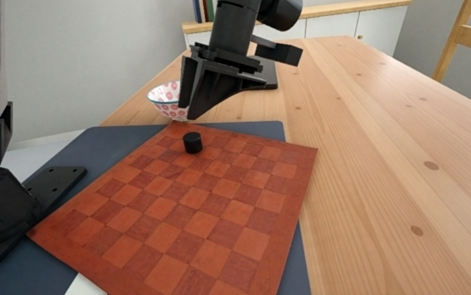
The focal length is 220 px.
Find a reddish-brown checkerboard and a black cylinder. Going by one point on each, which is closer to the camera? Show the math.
Reddish-brown checkerboard: at (247, 227), depth ≈ 23.7 cm
Black cylinder: at (191, 143), depth ≈ 34.2 cm
Comparison: 23.7 < 34.2
Closer to the camera: reddish-brown checkerboard
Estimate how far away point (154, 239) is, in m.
0.235
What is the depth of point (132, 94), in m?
1.899
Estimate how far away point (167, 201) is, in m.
0.278
